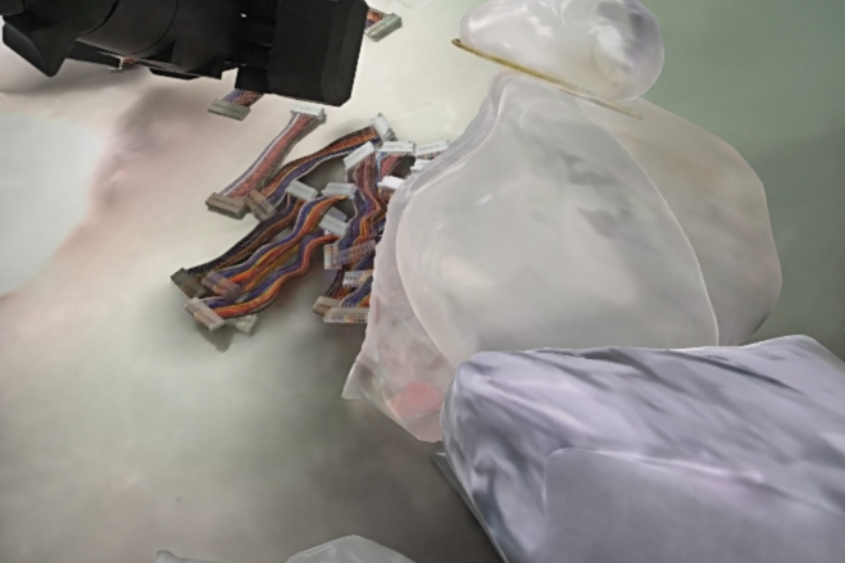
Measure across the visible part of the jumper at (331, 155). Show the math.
Physical size ≈ 10.4 cm
Opposite edges: (250, 208), (386, 120)
Apparent size = √((386 − 250)² + (208 − 120)²) = 162 px
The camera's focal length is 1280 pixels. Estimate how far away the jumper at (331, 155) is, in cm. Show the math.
Depth = focal length × physical size ÷ apparent size = 1280 × 10.4 ÷ 162 = 82.2 cm
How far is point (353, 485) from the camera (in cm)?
63.8
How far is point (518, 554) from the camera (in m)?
0.56
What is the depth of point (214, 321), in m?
0.72
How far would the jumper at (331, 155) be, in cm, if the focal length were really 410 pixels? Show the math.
Depth = focal length × physical size ÷ apparent size = 410 × 10.4 ÷ 162 = 26.3 cm
